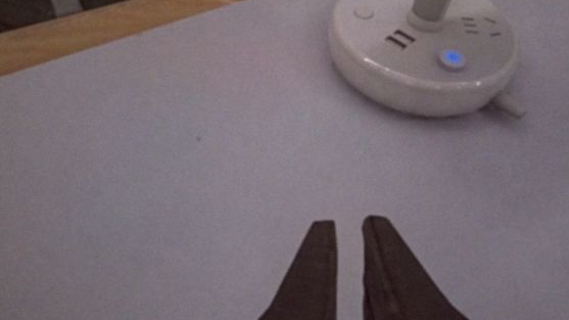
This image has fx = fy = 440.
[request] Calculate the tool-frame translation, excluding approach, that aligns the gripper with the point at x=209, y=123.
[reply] left 2.7 inches, down 1.9 inches
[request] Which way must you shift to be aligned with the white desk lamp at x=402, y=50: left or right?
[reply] right
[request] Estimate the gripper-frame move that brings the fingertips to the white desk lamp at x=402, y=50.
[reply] right 1.5 inches, down 0.7 inches, forward 6.4 inches
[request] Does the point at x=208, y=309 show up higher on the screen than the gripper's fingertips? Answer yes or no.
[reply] no
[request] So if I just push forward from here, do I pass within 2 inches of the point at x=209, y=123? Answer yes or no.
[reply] no
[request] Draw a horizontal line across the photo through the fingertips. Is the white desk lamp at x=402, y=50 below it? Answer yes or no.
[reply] no
